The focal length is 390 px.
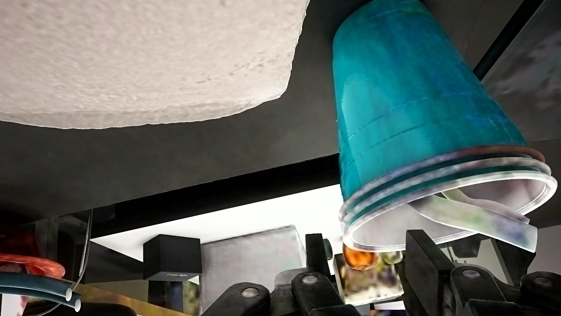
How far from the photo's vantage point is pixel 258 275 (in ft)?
2.596

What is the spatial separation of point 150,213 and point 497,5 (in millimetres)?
1245

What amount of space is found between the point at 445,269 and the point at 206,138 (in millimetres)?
231

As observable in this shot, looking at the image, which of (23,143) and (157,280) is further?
(157,280)

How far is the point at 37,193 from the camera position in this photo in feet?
1.180

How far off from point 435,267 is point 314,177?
55.8cm

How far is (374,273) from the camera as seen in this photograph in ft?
3.593

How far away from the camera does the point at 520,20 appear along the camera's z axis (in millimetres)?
243

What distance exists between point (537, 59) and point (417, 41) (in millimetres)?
136

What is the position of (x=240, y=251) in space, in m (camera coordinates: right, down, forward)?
(-0.083, 0.194, 0.819)

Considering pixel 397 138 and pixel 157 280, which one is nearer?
pixel 397 138

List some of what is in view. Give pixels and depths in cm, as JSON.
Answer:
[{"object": "small black box", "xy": [176, 256], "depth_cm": 75.3}, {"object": "blue cups", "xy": [393, 63], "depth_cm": 18.8}]

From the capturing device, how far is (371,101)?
18.4 cm

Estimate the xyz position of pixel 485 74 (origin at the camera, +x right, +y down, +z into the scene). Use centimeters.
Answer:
(14.6, -5.9, 27.9)

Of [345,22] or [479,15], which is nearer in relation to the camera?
[345,22]

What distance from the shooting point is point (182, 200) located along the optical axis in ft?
2.575

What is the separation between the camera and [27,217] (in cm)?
39.9

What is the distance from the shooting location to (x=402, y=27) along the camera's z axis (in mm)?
200
